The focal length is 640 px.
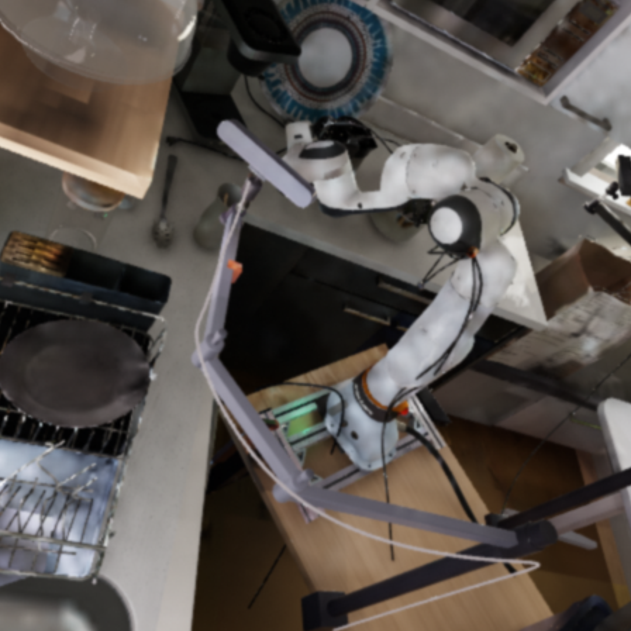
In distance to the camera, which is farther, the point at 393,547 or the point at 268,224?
the point at 268,224

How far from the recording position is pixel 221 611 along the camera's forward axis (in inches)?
79.80

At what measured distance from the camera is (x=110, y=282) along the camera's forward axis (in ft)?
3.915

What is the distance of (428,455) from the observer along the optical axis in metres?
1.788

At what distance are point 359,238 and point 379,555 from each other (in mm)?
852

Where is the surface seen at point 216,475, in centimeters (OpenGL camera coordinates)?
(-32.9, -52.8, -211.8)

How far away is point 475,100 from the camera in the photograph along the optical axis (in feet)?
7.153

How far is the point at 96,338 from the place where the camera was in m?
1.112

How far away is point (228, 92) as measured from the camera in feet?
5.978

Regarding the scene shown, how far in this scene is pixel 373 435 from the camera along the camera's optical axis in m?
1.567

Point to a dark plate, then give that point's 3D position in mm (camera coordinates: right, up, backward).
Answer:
(109, 361), at (-359, -79, -1097)

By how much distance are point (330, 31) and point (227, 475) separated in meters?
1.411

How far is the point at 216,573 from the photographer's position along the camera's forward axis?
2.078m

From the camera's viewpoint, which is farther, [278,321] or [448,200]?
[278,321]

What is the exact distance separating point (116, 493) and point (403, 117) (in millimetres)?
1628

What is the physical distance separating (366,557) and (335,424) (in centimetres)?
31.4

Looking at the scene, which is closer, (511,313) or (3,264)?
(3,264)

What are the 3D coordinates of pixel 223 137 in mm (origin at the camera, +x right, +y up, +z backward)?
(-132, 255, -904)
